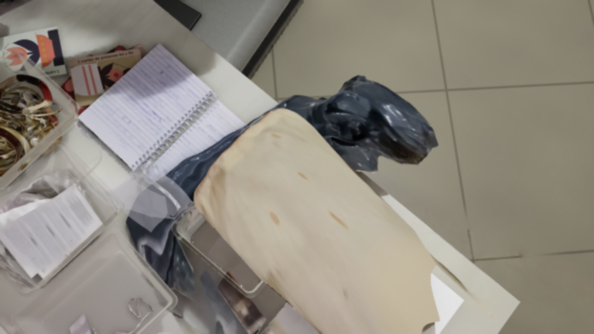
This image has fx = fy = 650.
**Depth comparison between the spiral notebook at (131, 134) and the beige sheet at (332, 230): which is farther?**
the spiral notebook

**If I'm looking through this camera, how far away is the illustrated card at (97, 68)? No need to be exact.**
about 85 centimeters

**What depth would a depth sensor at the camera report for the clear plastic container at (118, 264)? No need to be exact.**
about 79 centimeters

